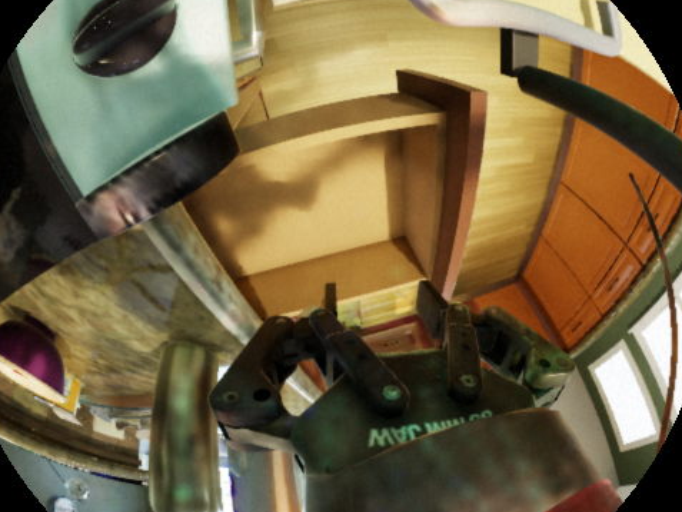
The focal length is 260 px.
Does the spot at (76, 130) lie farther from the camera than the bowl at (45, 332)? no
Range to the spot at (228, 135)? 11.8 cm
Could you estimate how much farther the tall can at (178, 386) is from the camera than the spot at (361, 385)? 7.9 cm
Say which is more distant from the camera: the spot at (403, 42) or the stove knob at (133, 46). the spot at (403, 42)
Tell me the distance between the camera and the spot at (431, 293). 14.4 cm
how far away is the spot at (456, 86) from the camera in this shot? 16.0 cm
